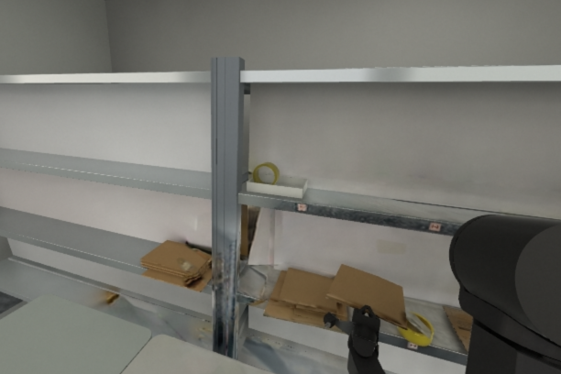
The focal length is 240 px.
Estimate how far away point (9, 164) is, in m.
1.179
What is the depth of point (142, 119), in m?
1.135
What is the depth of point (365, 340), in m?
0.567
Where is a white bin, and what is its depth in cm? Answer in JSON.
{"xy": [294, 192], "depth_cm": 79.8}
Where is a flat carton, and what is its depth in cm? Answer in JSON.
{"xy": [392, 305], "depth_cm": 72.0}
